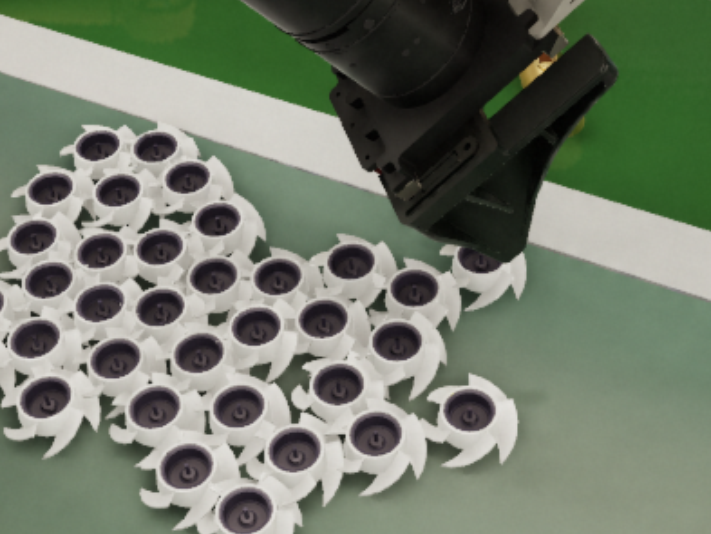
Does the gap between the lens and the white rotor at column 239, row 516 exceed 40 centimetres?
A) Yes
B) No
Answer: A
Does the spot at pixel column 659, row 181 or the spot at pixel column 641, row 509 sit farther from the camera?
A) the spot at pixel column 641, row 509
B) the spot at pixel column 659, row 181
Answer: B
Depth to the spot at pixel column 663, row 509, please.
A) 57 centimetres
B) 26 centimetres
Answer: A
